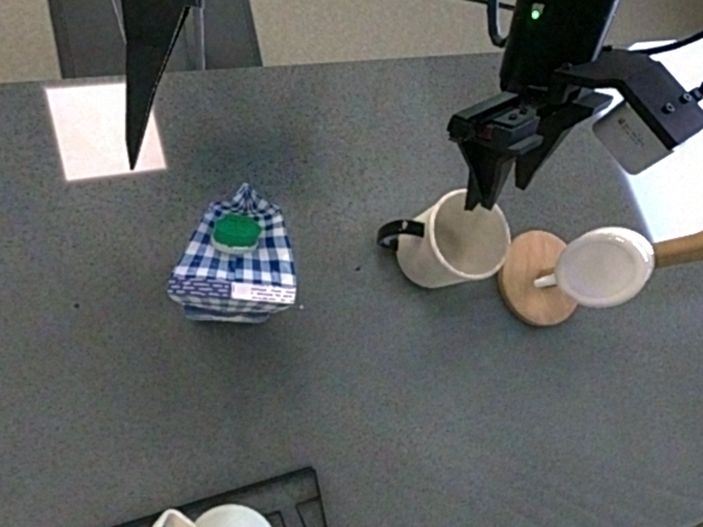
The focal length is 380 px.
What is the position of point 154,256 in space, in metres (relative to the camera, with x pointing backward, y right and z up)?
(-0.380, -0.212, 0.003)

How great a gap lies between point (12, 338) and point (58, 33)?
1.006m

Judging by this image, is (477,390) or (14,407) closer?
(14,407)

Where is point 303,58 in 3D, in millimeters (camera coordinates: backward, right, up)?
(-1501, -202, 735)

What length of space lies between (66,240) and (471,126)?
14.82 inches

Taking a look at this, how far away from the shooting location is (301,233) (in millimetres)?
445

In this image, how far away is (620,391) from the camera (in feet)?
1.847

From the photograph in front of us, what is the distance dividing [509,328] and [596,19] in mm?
354

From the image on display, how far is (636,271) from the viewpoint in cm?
36.2

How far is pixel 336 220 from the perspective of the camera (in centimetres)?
46.4

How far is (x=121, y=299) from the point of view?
35.9cm

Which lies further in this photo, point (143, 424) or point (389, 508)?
point (389, 508)

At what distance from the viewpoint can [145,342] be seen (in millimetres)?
358

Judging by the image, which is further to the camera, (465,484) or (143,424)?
(465,484)

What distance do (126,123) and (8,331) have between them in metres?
0.293

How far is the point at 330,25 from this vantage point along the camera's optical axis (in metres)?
1.574

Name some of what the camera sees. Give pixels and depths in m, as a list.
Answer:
- white cup [481,249]: 0.467 m
- small white mug [602,267]: 0.377 m

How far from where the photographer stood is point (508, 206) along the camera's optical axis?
561 mm
